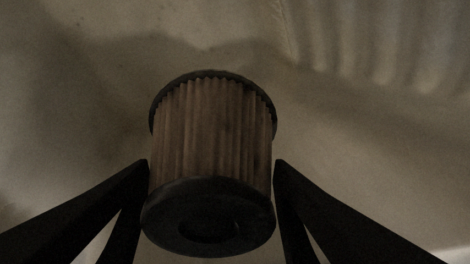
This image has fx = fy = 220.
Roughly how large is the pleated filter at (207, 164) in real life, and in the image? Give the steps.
True size ≈ 8.2 cm
Opposite edges: (207, 258), (209, 68)
Apparent size = √((209 − 207)² + (258 − 68)²) = 190 px
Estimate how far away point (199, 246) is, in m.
0.090
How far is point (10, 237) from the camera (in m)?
0.047
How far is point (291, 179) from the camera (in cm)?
7.7
